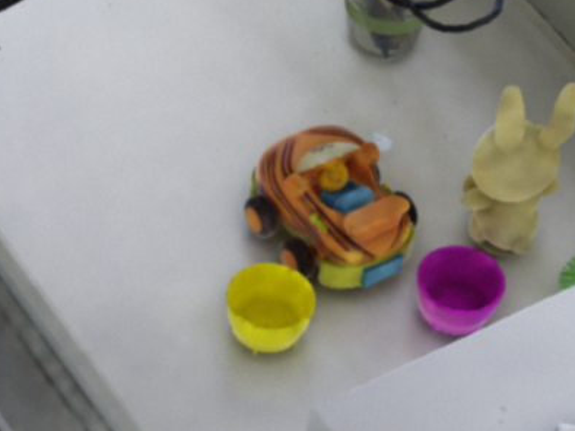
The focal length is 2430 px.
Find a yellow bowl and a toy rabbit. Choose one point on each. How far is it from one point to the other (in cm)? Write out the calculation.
Yellow bowl: at (264, 300), depth ≈ 163.4 cm
Toy rabbit: at (505, 212), depth ≈ 164.7 cm
Offset in the image plane ≈ 17.4 cm
Depth offset = 164.7 - 163.4 = 1.3 cm
Distance = √(offset in the image plane² + depth offset²) = √(17.4² + 1.3²) = 17.4 cm
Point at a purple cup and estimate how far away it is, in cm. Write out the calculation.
Location: (472, 275)
Edges: (460, 245), (460, 334)
Size in pixels = 334 - 245 = 89 px
True size ≈ 6.2 cm
Depth = focal length · true size / size in pixels = 2430 · 6.2 / 89 = 169.3 cm
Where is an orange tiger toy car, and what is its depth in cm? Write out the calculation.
Location: (356, 208)
Edges: (282, 138), (374, 283)
Size in pixels = √((374 - 282)² + (283 - 138)²) = 172 px
True size ≈ 11.8 cm
Depth = focal length · true size / size in pixels = 2430 · 11.8 / 172 = 166.7 cm
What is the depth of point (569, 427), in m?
1.303
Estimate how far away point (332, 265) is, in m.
1.624
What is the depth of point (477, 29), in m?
1.810
